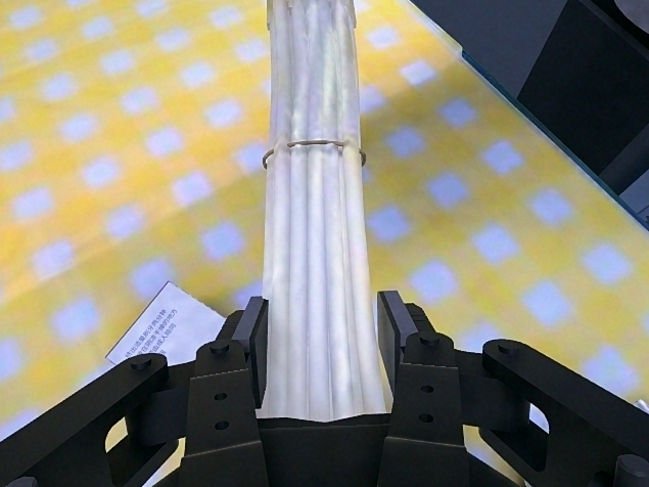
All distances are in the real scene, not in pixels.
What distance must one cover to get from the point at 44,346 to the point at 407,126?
307 mm

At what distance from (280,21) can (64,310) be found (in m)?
0.233

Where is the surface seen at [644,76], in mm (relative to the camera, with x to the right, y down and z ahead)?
(288, -151, 395)

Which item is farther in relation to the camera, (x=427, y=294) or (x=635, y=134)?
(x=635, y=134)

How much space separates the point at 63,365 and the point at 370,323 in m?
0.234

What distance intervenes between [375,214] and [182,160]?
15.8 centimetres

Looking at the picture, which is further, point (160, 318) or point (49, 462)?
point (160, 318)

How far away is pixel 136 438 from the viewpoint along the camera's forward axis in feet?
0.349

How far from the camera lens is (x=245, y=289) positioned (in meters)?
0.299

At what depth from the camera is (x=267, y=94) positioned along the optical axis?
37.4 cm

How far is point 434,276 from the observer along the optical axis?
0.986ft

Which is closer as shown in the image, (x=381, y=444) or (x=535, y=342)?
(x=381, y=444)

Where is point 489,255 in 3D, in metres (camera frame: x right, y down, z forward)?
(0.115, 0.008, 0.307)

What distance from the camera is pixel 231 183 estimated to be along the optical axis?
33.6 cm

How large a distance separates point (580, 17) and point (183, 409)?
1.647ft

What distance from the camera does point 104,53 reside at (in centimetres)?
39.9

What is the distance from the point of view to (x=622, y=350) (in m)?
0.277

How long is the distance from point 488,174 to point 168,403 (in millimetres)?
296

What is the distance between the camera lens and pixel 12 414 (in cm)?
26.7

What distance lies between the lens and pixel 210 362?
107 mm

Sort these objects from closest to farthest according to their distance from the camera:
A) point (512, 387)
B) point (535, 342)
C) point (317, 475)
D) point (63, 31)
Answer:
point (317, 475), point (512, 387), point (535, 342), point (63, 31)

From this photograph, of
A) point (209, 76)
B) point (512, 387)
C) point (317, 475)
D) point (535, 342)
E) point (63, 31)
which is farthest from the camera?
point (63, 31)

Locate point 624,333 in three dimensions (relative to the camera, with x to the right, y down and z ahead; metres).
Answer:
(0.193, 0.058, 0.282)
